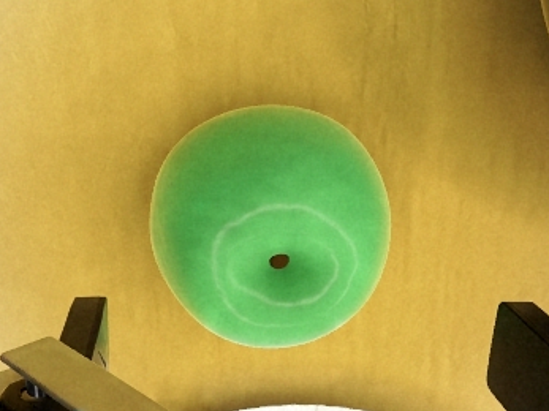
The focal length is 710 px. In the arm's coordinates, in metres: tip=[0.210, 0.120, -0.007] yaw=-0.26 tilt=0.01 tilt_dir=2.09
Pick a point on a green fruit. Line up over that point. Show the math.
Green fruit: pixel (282, 206)
Where the gripper would land: (269, 256)
Error right in the image: about 0.002 m
Error up in the image: about 0.017 m
Image right, in the arm's axes = (cos(yaw), sin(yaw)) = (cos(-0.26), sin(-0.26)) = (0.966, -0.257)
Image up, in the arm's axes = (-sin(yaw), cos(yaw)) = (0.257, 0.966)
Move = error right * image right + error up * image up = 0.002 * (0.966, -0.257) + 0.017 * (0.257, 0.966) = (0.006, 0.016) m
Target = tip + move = (0.210, 0.120) + (0.006, 0.016) = (0.216, 0.136) m
Length of the move = sqrt(0.006^2 + 0.016^2) = 0.017 m
Already lined up (within 0.02 m)? 0.017 < 0.02, so yes
